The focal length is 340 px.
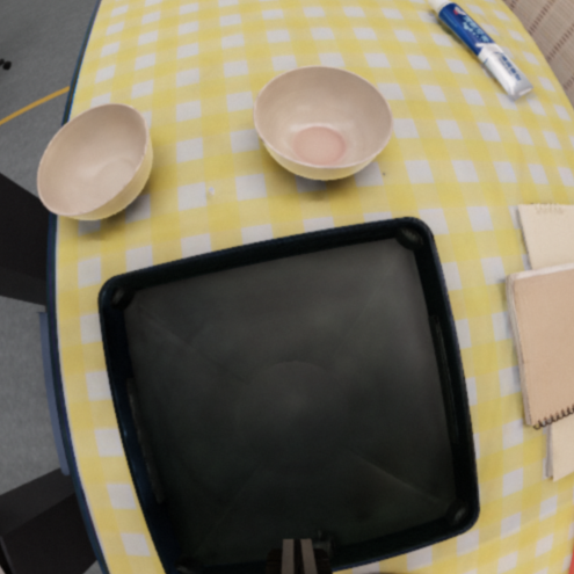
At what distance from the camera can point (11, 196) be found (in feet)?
1.29

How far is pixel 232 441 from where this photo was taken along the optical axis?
0.864 feet

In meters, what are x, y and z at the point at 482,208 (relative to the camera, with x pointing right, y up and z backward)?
(0.200, 0.085, -0.308)

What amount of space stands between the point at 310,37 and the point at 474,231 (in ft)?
0.99

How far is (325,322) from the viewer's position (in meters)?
0.28

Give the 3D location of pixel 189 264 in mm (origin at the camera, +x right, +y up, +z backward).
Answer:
(-77, 18, -264)

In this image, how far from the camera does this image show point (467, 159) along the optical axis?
31.9cm

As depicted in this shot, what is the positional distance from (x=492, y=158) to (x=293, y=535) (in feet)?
1.42

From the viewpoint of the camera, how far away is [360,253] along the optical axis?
11.49 inches

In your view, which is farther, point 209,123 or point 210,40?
point 210,40

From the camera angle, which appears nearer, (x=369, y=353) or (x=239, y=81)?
(x=369, y=353)

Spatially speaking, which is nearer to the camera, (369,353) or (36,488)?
(369,353)

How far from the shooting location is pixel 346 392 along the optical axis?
0.892ft

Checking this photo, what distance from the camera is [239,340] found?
279 mm

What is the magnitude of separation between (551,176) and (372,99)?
246 mm

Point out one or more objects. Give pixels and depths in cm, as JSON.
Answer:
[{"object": "black tray", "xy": [363, 327], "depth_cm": 28.1}, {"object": "small brown spiral notebook", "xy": [551, 307], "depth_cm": 26.9}]

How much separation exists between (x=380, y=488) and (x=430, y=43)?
52.6cm

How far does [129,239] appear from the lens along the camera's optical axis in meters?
0.30
